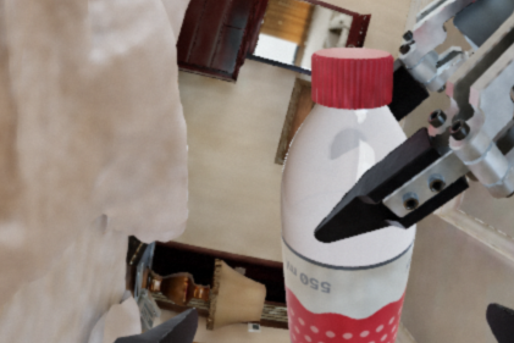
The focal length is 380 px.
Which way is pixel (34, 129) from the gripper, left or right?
Left!
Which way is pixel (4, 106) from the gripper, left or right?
Left!
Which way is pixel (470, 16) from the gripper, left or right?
Right!
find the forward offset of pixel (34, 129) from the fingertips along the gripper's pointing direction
About 4.5 in, forward only.
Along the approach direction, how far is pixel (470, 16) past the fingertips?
Close to 0.7 in.
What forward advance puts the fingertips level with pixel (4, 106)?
About 0.6 in.
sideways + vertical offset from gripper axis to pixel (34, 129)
Go 8.6 in left and 2.6 in up.
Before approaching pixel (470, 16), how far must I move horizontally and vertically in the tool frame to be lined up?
Shift 2.0 in right and 4.2 in up.
